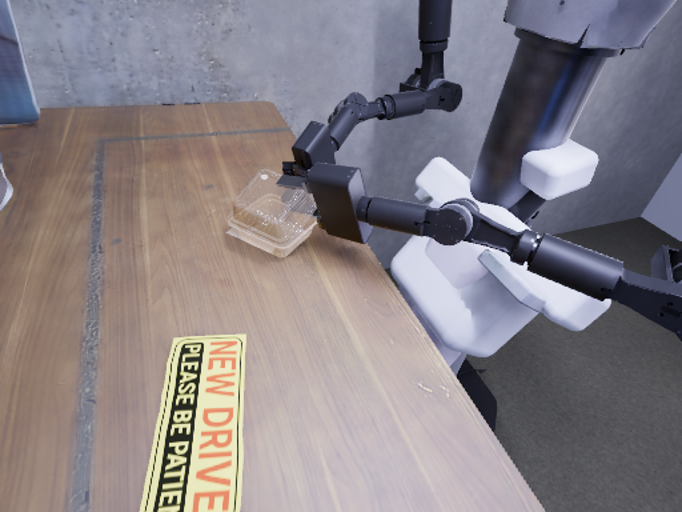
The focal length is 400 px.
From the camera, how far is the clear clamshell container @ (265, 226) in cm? 67.1
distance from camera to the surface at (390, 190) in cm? 175.4
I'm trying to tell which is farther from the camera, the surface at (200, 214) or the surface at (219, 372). surface at (200, 214)
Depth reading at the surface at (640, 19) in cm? 63.2
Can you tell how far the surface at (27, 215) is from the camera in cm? 74.5
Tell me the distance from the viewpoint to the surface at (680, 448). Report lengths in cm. 146.9
